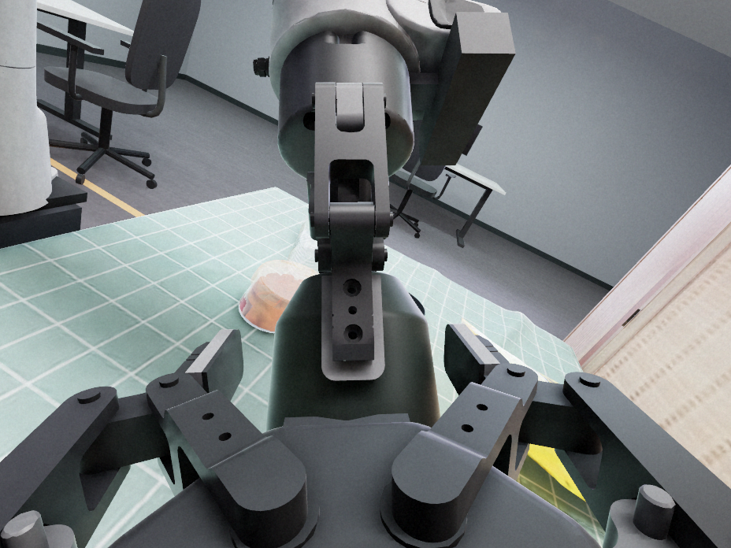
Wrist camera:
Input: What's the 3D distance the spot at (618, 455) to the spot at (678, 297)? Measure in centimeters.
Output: ~68.1 centimetres.
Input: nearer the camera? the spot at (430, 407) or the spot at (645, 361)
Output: The spot at (430, 407).
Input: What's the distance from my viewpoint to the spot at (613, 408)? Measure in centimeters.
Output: ~9.0 centimetres.
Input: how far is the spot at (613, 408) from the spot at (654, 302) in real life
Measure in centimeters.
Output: ~68.6 centimetres.
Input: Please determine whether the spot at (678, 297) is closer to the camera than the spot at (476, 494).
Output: Nope.
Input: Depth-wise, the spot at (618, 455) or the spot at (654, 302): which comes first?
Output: The spot at (618, 455).
